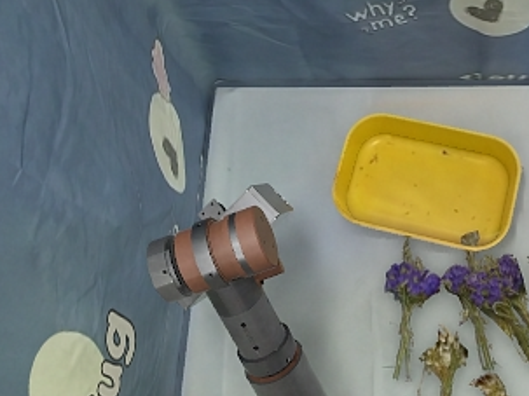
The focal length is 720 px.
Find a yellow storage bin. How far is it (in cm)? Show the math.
Pixel: (374, 191)
Edges: (338, 161), (514, 200)
Size in the image = √((514 - 338)² + (200 - 161)²) = 180 px
Physical size ≈ 24.6 cm
Distance = focal length × physical size / size in the image = 720 × 24.6 / 180 = 98.4 cm
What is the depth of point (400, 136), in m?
1.047
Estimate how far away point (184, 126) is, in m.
0.958
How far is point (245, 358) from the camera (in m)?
0.653
